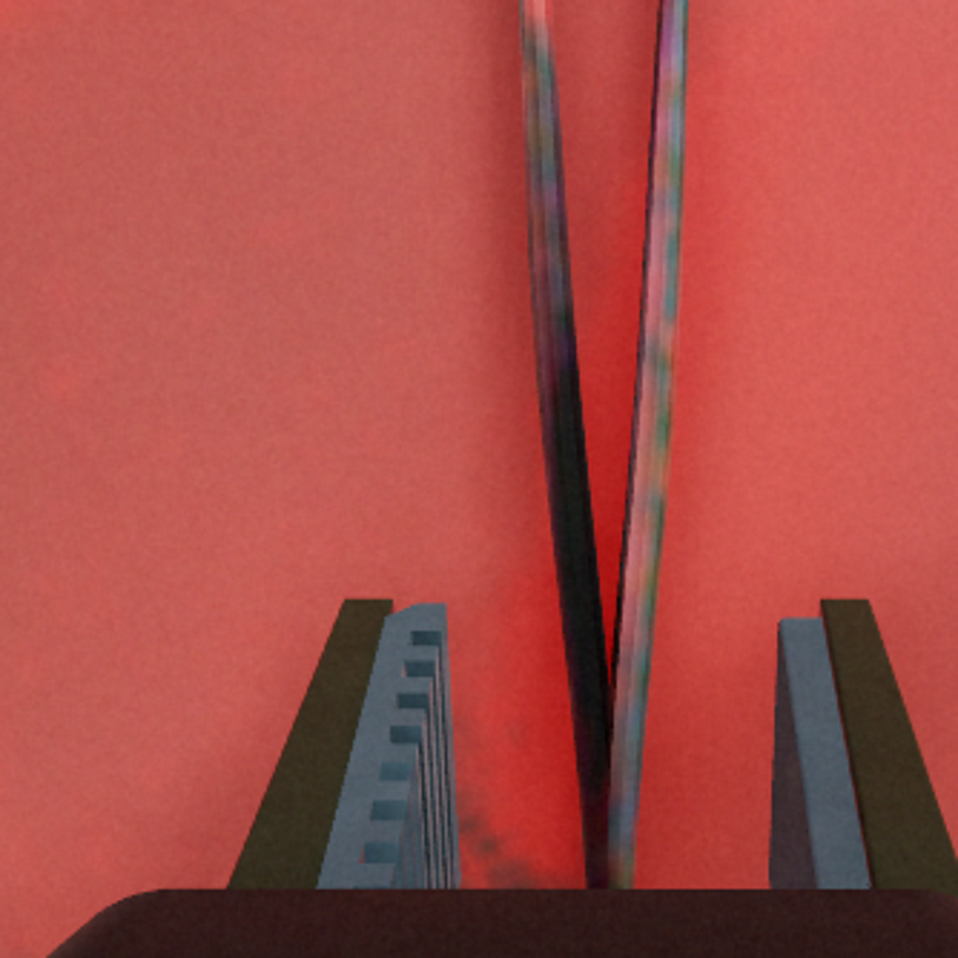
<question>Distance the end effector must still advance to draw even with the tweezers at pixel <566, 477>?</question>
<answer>2.0 cm</answer>
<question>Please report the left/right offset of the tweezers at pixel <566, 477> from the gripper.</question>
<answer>Left 0.3 cm</answer>
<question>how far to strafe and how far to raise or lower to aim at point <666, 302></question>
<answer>Right 0.5 cm, up 2.5 cm</answer>
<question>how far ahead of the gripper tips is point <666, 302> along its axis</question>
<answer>2.6 cm</answer>
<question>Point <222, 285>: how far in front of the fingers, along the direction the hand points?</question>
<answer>3.5 cm</answer>
